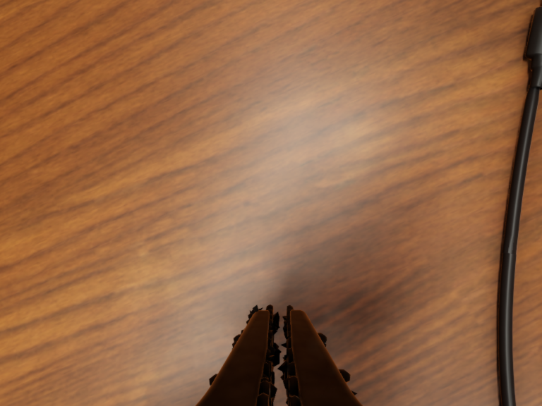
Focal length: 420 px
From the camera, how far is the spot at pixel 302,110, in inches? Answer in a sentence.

From where the picture was taken, the spot at pixel 302,110 is about 6in away.

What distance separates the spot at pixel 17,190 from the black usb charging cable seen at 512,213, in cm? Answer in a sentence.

The vector from the spot at pixel 17,190 to the black usb charging cable seen at 512,213 has a length of 18cm.

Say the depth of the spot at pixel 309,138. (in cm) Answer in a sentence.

The camera sees the spot at pixel 309,138 at a depth of 16cm.

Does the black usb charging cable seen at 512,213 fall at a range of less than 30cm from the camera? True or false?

true

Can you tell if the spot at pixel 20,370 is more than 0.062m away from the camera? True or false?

true

